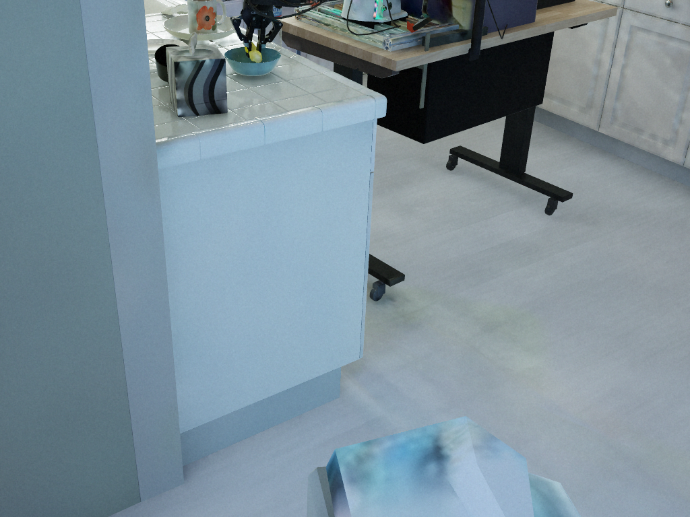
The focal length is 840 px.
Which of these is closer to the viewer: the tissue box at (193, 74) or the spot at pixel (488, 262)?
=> The tissue box at (193, 74).
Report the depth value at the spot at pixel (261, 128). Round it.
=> 187 centimeters.
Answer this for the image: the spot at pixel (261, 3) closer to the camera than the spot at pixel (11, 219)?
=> No.
